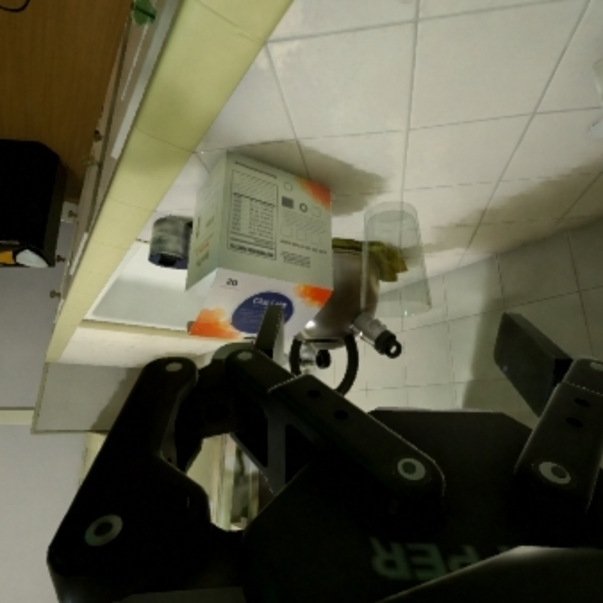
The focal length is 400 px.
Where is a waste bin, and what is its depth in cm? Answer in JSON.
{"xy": [20, 198], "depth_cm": 162.7}
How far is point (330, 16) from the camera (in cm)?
26.9
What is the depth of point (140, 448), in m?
0.078
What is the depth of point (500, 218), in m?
0.544
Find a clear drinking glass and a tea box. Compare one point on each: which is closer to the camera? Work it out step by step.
Clear drinking glass: pixel (404, 295), depth ≈ 44.9 cm
Tea box: pixel (250, 234), depth ≈ 39.4 cm
Compare the depths: 39.4 < 44.9
Closer to the camera: tea box
